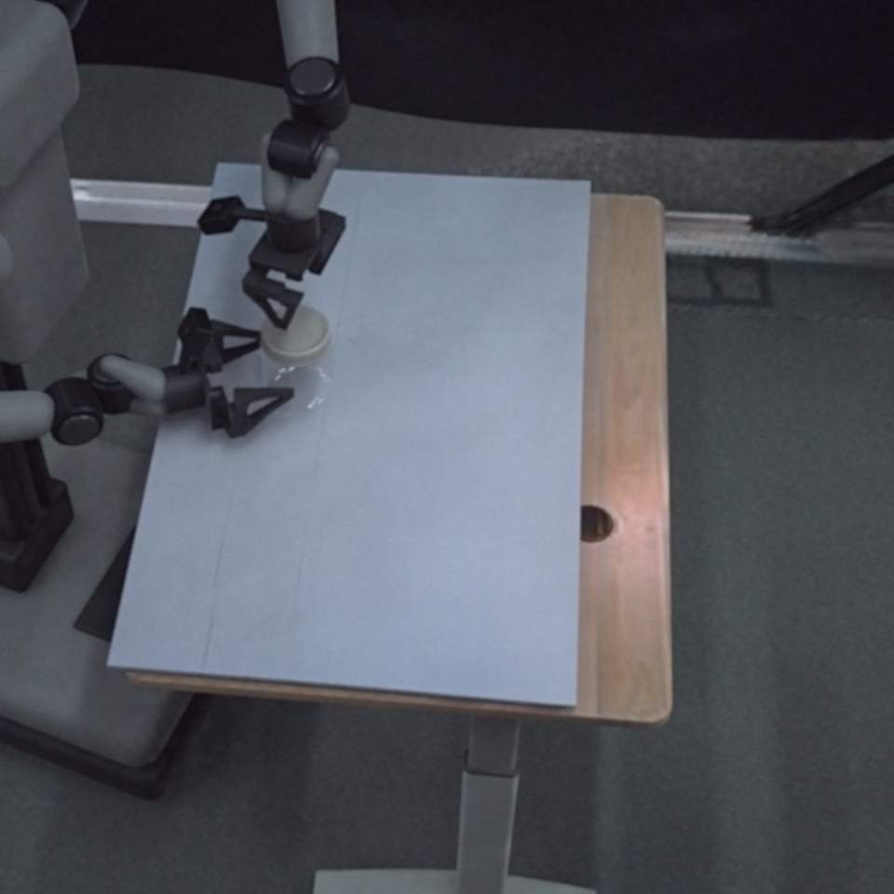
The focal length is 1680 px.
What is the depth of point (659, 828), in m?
2.36
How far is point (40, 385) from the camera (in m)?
2.94
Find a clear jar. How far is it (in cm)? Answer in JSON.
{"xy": [317, 379], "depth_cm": 196.1}
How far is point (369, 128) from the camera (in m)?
3.33
